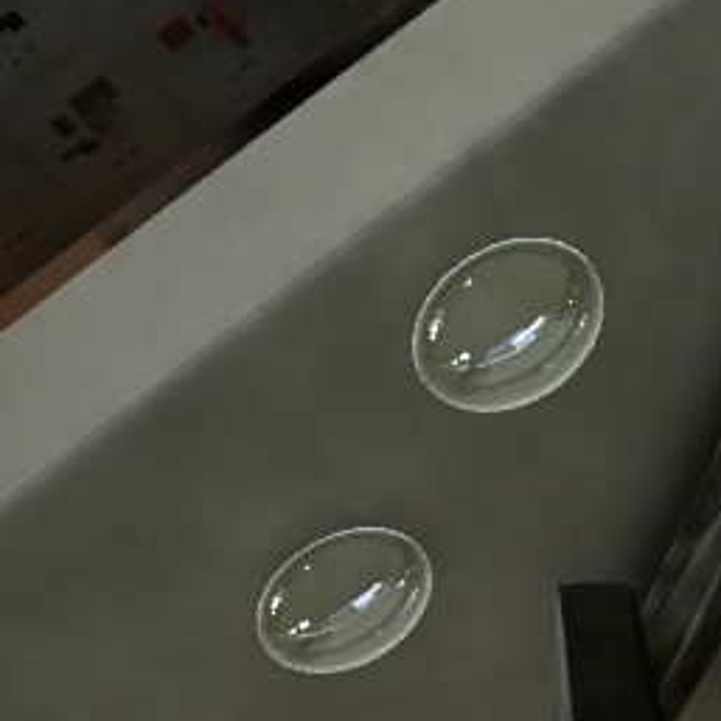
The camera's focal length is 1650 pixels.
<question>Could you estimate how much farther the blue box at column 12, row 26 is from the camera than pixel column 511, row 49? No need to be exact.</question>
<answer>The gap is 23cm.</answer>
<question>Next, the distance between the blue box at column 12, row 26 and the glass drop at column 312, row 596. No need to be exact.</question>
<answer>Looks like 24cm.</answer>
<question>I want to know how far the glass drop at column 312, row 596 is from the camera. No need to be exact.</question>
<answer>The glass drop at column 312, row 596 sits about 17cm away.</answer>
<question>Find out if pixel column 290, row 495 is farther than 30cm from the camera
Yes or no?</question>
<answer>no</answer>
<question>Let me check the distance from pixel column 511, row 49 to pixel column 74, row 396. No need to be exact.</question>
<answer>About 5cm apart.</answer>
